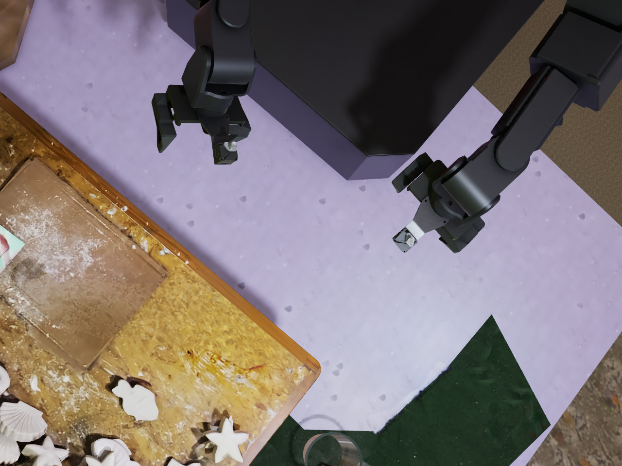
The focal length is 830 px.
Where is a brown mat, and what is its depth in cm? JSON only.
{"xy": [98, 287], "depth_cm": 132.1}
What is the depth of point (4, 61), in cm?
166.0
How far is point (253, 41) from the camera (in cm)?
150.3
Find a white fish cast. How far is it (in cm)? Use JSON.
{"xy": [138, 405], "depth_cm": 128.6}
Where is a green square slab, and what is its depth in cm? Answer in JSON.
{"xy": [14, 241], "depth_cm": 129.3}
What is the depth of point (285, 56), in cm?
150.7
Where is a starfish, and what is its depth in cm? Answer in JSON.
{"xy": [37, 455], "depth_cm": 122.8}
